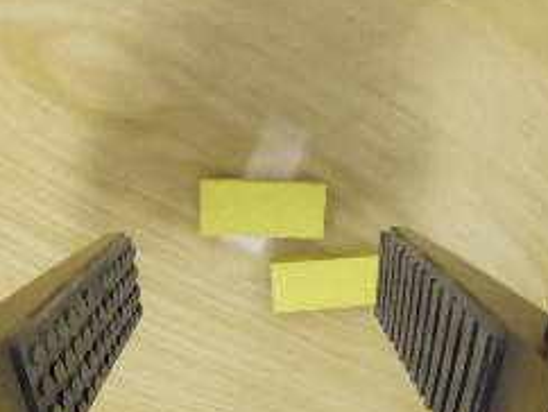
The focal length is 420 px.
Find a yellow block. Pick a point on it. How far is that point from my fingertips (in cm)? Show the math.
Where the fingertips would meet: pixel (258, 271), depth: about 10.3 cm
Yellow block: pixel (272, 211), depth: about 14.9 cm
Forward = object depth - fingertip depth = 14.9 - 10.3 = 4.6 cm
Right of the fingertips: about 0.6 cm
Down from the fingertips: about -2.0 cm
Straight-line distance = sqrt(forward^2 + right^2 + down^2) = sqrt(4.6^2 + 0.6^2 + (-2.0)^2) = 5.1 cm
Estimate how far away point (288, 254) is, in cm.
16.2
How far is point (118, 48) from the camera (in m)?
0.14
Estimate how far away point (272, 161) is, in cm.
15.1
